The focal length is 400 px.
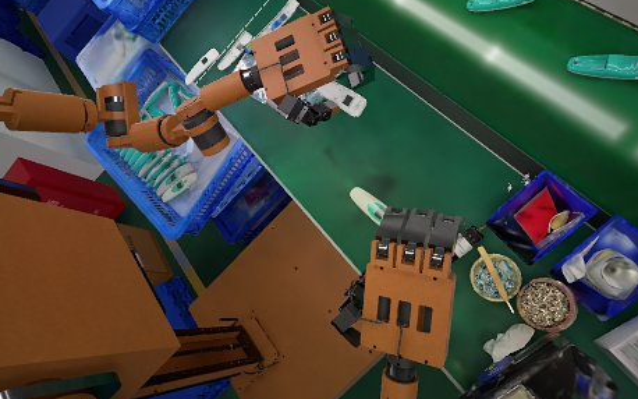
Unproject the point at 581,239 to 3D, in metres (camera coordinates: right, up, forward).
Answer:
(0.453, -0.068, 0.702)

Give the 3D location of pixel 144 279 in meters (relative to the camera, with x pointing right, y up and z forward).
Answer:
(-0.307, -0.140, 0.699)

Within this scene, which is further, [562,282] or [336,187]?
[336,187]

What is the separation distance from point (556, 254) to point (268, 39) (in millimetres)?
635

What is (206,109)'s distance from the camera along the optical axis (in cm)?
79.2

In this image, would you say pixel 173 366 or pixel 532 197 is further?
pixel 173 366

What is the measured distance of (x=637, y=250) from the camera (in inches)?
26.22

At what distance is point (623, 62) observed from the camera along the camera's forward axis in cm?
72.5

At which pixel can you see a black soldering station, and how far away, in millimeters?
[560,373], 575 millimeters

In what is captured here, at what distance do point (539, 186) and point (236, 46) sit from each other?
85.4 cm

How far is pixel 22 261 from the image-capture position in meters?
0.527

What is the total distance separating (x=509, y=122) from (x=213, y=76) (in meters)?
0.789

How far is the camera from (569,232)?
65.6 cm

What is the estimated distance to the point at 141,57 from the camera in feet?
4.635

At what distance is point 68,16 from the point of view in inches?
82.15

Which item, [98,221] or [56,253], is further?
[98,221]

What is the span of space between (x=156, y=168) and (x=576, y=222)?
118.6 centimetres

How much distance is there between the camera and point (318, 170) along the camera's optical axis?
0.939 m
